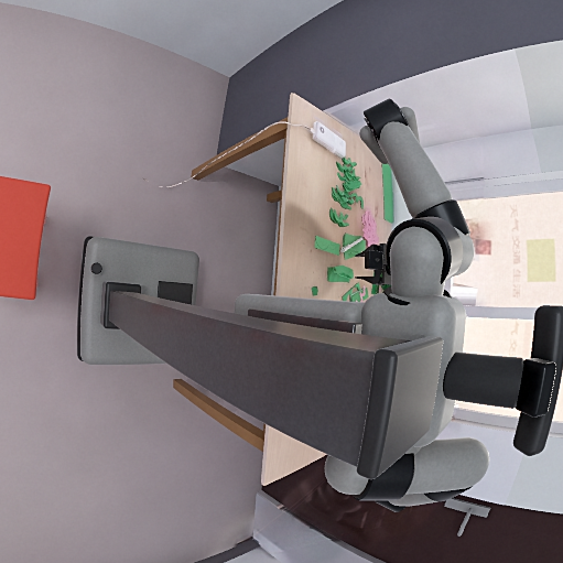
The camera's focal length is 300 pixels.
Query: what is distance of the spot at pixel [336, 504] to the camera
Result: 1298 millimetres
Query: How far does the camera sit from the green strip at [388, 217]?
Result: 1181 millimetres
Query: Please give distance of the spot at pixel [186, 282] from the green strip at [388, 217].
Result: 865 millimetres
